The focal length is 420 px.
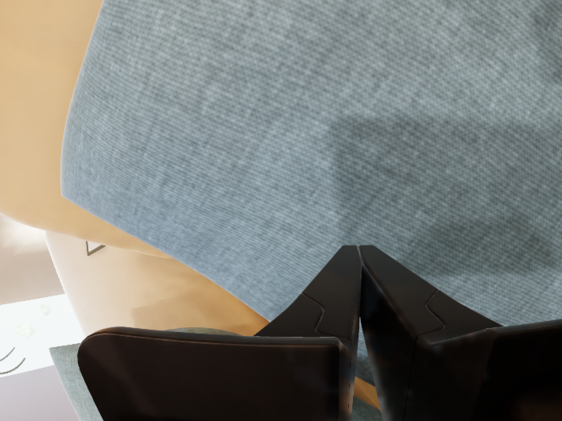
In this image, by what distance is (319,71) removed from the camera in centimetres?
13.1

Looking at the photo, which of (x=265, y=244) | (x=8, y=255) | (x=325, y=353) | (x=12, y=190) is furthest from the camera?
(x=8, y=255)

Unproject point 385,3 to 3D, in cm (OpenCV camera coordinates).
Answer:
(3.2, -6.6, 11.7)

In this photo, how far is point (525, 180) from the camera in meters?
0.13

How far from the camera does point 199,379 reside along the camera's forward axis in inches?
1.57

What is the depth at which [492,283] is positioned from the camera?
0.513 ft

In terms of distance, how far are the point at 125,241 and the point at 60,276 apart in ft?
0.83

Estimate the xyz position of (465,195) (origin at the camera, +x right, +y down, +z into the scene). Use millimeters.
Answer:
(67, -5, 140)

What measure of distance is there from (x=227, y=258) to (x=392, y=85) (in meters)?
0.11

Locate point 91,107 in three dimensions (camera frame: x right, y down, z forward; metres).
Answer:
(-0.091, -0.047, 0.180)

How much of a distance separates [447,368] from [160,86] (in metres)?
0.14

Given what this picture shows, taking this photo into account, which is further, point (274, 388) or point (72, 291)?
point (72, 291)

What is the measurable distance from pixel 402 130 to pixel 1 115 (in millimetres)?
323

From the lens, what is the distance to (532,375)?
1.44 inches

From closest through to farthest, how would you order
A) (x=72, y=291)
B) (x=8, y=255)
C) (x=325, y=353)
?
(x=325, y=353), (x=72, y=291), (x=8, y=255)

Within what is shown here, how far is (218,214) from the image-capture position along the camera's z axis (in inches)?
6.97

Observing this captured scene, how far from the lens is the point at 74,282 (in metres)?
0.54

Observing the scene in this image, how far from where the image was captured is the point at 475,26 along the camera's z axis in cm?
11.5

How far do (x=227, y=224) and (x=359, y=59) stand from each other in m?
0.09

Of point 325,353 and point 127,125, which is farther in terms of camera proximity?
point 127,125

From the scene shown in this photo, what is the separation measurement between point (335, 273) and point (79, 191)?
20.3 cm

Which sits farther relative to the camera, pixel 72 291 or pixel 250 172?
pixel 72 291

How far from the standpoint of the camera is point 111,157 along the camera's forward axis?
18.7 centimetres
